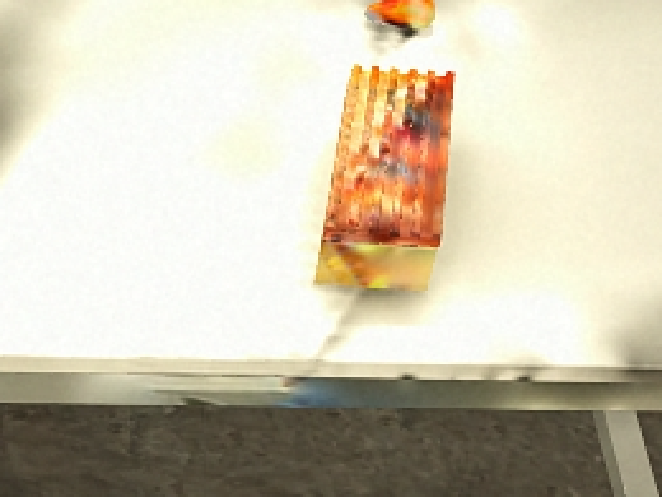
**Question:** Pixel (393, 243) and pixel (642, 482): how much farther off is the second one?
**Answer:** 0.65 m

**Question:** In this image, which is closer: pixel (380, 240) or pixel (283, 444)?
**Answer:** Pixel (380, 240)

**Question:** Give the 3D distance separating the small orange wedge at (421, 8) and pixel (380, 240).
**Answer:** 0.38 m

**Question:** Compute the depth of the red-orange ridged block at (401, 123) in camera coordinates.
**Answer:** 1.27 m

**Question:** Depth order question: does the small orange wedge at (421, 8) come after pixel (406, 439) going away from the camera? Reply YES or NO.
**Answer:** NO

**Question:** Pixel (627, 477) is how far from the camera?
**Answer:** 1.83 m

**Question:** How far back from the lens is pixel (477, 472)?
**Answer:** 2.05 m

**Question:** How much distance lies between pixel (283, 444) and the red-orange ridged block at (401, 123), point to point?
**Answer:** 0.88 m

